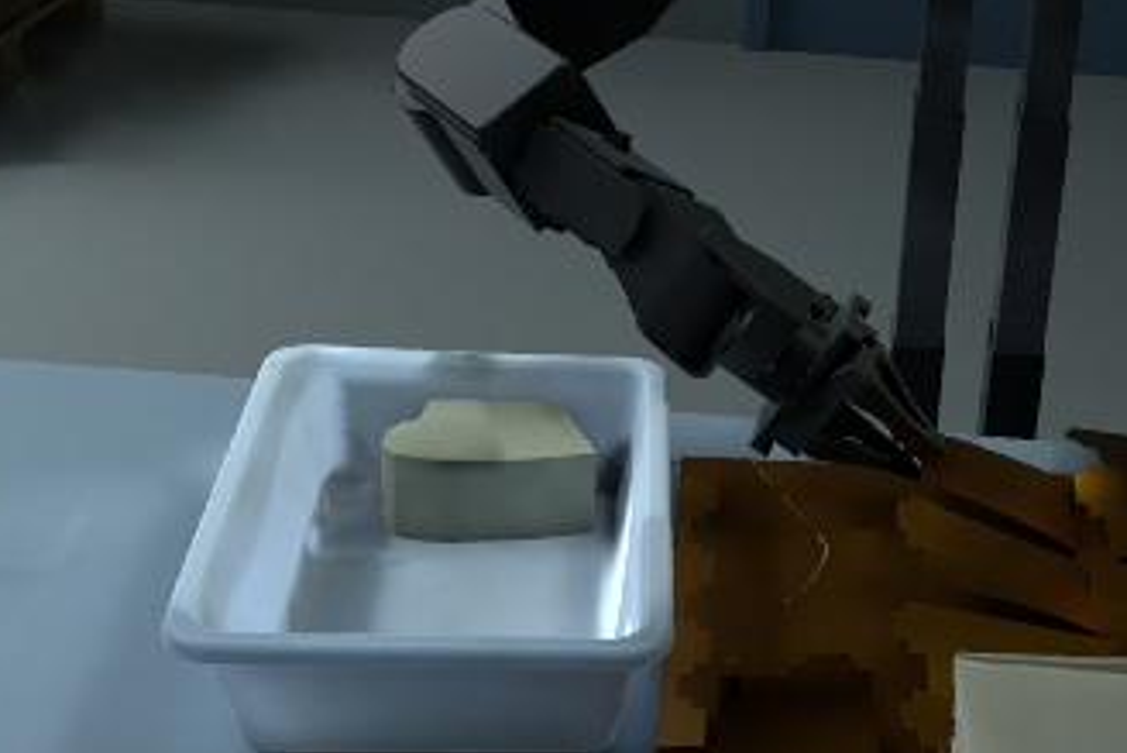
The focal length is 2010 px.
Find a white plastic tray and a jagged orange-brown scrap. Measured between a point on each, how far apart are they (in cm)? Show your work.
White plastic tray: at (259, 596), depth ≈ 108.1 cm
Jagged orange-brown scrap: at (671, 727), depth ≈ 103.6 cm
Gap across the image ≈ 23.4 cm
Depth gap = 108.1 - 103.6 = 4.5 cm
Straight-line distance = √(gap across the image² + depth gap²) = √(23.4² + 4.5²) = 23.8 cm
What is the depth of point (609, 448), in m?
1.268
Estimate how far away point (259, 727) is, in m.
0.999
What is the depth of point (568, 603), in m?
1.154
